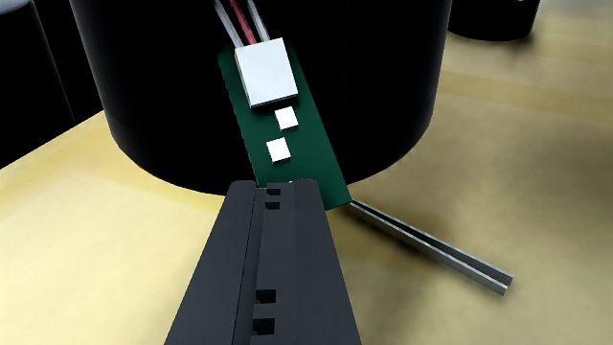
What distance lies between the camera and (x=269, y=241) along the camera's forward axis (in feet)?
0.171

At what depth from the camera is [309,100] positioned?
0.078 metres

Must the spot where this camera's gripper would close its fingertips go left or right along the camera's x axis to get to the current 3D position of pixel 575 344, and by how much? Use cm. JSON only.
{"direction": "right", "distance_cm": 10.8}

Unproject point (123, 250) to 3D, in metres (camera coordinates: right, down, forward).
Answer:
(-0.086, 0.037, 0.213)

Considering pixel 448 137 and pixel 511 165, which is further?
pixel 448 137

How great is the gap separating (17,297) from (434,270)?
180mm

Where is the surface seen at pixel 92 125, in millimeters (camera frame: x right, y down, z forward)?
(-145, -32, 307)

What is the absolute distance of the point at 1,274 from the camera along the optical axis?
0.660 ft

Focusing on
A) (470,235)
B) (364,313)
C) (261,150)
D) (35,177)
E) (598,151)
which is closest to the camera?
(261,150)

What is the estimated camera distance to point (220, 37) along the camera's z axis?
79 millimetres

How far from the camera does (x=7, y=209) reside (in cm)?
23.7

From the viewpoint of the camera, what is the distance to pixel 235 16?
0.255 ft

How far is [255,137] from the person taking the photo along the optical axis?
2.94 inches

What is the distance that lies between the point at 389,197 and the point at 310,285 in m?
0.204

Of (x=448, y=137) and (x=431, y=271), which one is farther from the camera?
(x=448, y=137)

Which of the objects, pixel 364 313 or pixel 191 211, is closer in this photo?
pixel 364 313

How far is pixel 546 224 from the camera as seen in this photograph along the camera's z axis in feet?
0.747

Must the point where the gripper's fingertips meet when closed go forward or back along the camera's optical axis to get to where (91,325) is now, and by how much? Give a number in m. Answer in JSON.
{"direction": "forward", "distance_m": 0.110}

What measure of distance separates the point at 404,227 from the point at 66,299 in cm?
15.4

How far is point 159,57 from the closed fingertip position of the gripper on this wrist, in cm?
3.7

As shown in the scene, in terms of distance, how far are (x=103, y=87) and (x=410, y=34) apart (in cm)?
6.4

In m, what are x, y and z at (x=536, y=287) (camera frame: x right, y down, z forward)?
(0.100, 0.050, 0.196)

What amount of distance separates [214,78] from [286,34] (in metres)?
0.015

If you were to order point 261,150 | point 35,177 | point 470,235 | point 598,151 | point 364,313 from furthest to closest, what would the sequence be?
point 598,151, point 35,177, point 470,235, point 364,313, point 261,150

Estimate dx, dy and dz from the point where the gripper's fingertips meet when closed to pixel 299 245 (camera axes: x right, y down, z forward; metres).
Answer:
(0.004, 0.000, -0.018)

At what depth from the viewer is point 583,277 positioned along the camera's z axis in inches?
7.88
